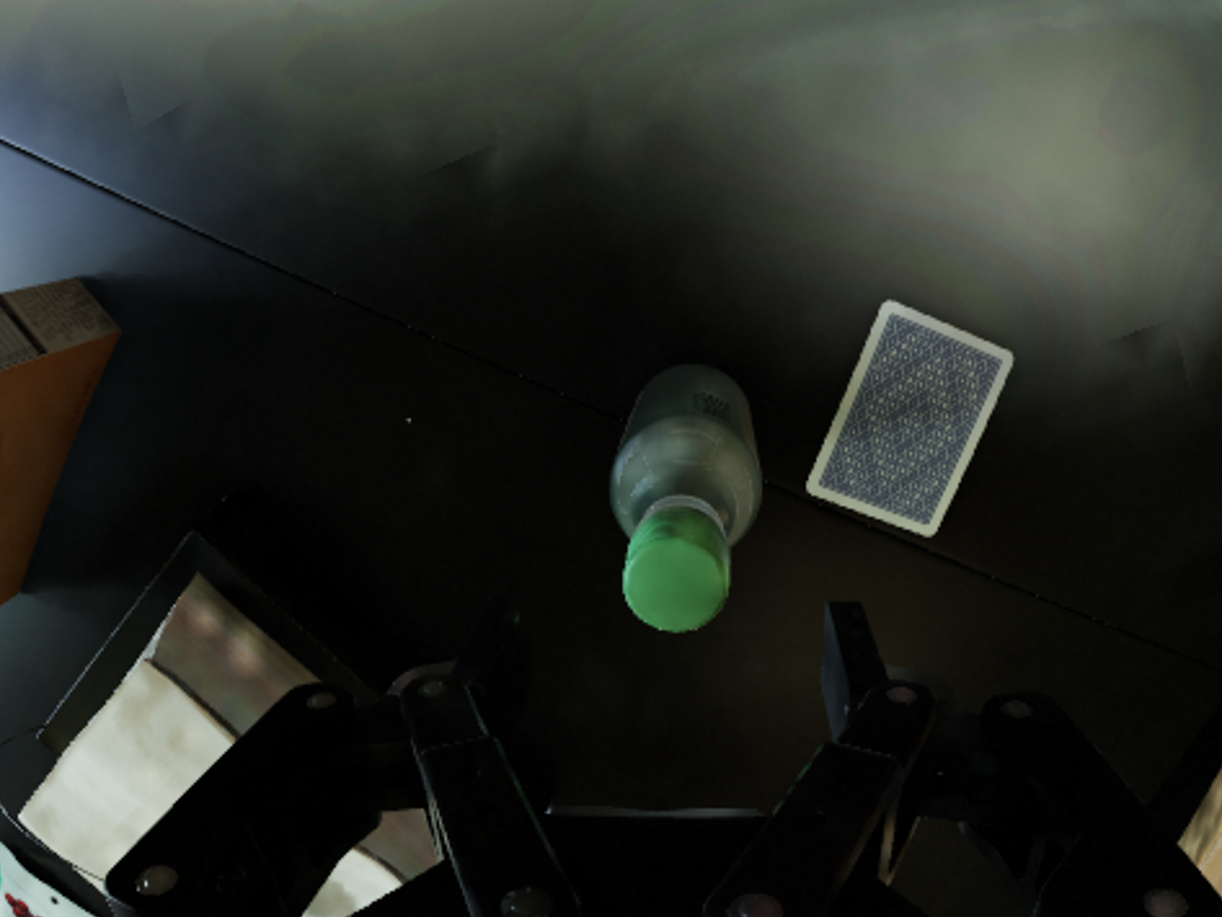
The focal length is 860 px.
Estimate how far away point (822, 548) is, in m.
0.373
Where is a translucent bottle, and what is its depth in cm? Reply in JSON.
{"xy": [678, 409], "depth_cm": 26.8}
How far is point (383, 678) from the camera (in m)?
0.363
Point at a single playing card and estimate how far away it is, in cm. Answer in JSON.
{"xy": [902, 383], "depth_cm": 35.3}
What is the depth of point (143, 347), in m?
0.351
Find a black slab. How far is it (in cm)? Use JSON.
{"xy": [308, 616], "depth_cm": 35.0}
